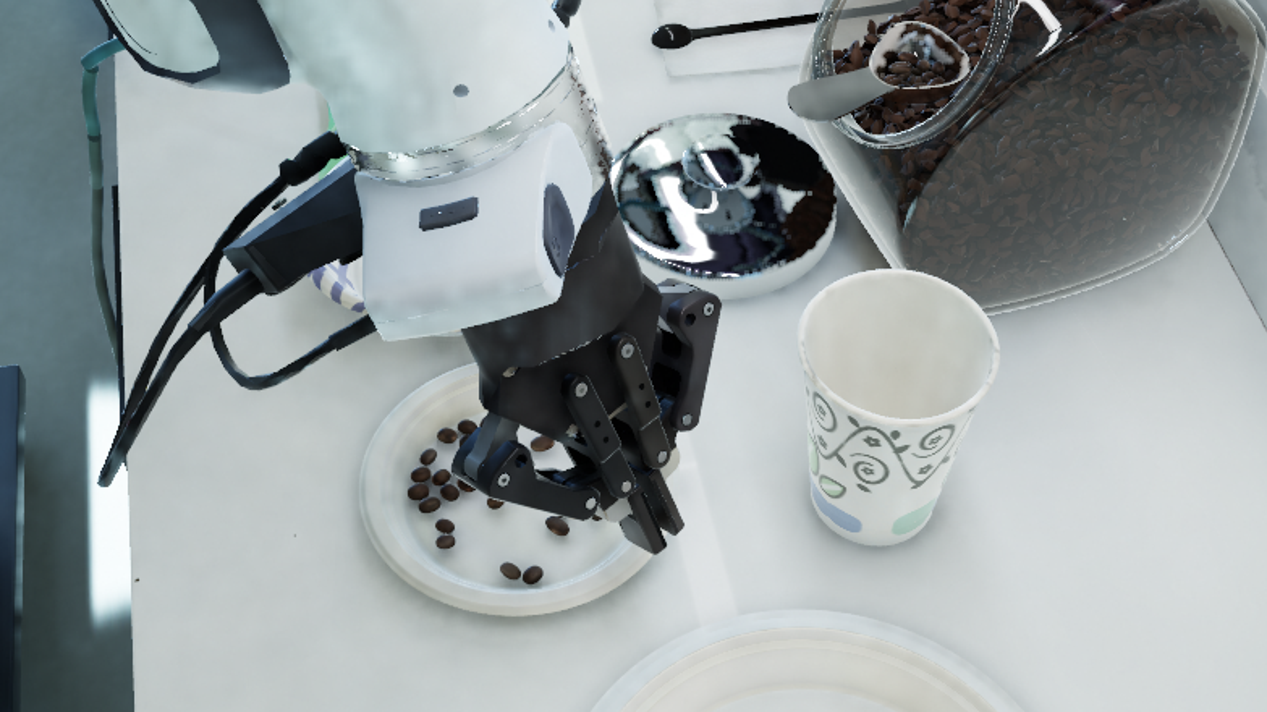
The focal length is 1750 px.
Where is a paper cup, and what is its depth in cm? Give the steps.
Location: (887, 330)
Endpoints: (818, 516), (931, 276)
Apparent span = √((931 - 818)² + (516 - 276)²) = 265 px
Physical span ≈ 13.0 cm
Depth = focal length × physical span / apparent span = 1750 × 13.0 / 265 = 85.8 cm
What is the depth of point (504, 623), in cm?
81.2
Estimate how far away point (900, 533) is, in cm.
83.6
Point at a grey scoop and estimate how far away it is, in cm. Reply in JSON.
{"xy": [809, 96], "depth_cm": 85.7}
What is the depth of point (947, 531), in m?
0.851
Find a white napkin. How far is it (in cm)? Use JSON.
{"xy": [733, 0], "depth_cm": 108.5}
